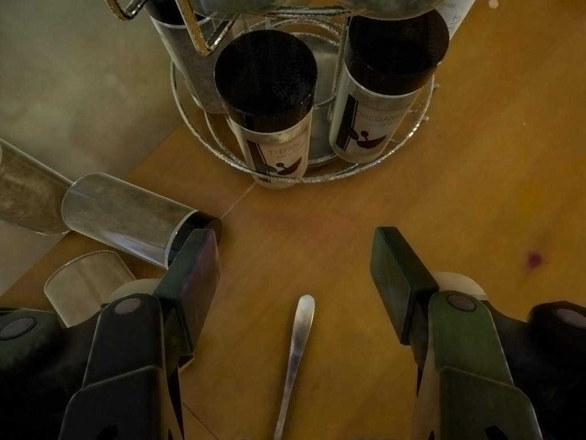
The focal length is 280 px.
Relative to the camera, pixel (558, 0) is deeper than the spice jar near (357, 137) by 4 inches.
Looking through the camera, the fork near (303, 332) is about 7 inches away.
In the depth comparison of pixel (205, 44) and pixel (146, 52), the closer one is pixel (205, 44).
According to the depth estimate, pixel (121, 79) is 8 inches from the camera.
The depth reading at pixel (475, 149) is 9 inches.
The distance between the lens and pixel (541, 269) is 8 inches.
